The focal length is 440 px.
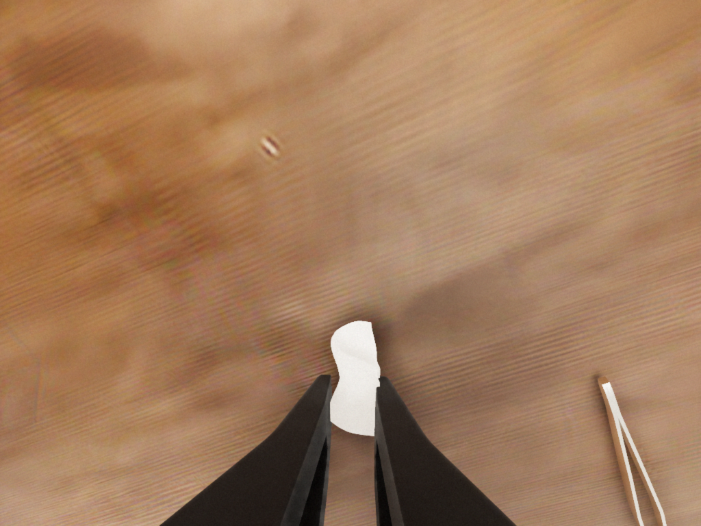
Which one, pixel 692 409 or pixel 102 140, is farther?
pixel 692 409

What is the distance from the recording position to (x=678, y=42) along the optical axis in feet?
0.29

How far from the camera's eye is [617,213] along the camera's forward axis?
0.10m

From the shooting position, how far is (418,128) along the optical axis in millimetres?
97

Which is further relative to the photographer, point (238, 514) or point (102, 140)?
point (102, 140)

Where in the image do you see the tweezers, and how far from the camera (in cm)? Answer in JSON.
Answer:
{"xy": [616, 424], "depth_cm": 12.2}

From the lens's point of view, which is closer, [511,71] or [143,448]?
[511,71]

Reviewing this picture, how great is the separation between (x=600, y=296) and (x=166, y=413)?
0.13 metres

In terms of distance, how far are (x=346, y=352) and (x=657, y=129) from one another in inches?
3.37

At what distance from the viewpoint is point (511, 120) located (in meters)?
0.10

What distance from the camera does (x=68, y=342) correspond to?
0.12m

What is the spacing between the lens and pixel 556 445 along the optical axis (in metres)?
0.14

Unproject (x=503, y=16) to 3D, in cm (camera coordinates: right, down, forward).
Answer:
(3.1, -5.0, 8.8)

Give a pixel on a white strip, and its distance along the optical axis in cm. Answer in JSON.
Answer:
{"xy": [346, 340], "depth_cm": 10.4}

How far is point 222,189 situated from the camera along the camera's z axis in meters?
0.10

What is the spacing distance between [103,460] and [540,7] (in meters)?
0.18

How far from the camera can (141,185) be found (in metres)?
0.10

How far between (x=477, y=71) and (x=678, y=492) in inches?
5.84

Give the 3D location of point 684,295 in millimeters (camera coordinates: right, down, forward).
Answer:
(86, 8, 113)
